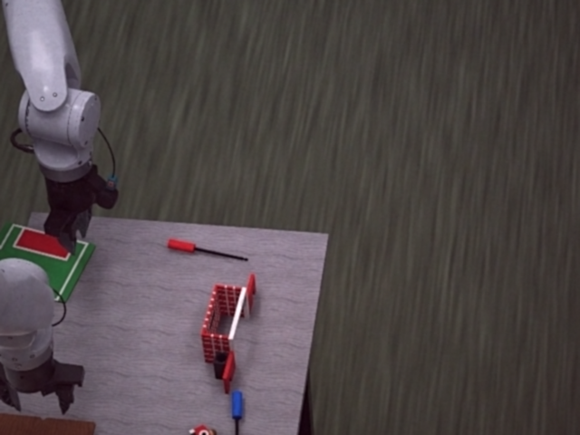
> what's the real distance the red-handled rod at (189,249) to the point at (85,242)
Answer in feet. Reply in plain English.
Taking depth into account, the red-handled rod at (189,249) and the point at (85,242) are 0.5 feet apart.
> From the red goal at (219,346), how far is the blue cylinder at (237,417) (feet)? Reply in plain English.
The estimated distance from the blue cylinder at (237,417) to the red goal at (219,346) is 0.3 feet.
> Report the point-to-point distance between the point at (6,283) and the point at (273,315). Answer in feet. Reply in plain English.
Measured point to point, the point at (6,283) and the point at (273,315) are 2.0 feet apart.
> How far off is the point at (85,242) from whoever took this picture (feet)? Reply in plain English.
The point at (85,242) has a depth from the camera of 9.6 feet.
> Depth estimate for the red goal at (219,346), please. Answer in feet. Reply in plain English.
Looking through the camera, the red goal at (219,346) is about 9.0 feet away.
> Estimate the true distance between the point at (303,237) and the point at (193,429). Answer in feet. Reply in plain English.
The direct distance between the point at (303,237) and the point at (193,429) works out to 1.2 feet.
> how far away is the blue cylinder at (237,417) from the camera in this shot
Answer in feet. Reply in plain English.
The blue cylinder at (237,417) appears at a camera distance of 8.8 feet.
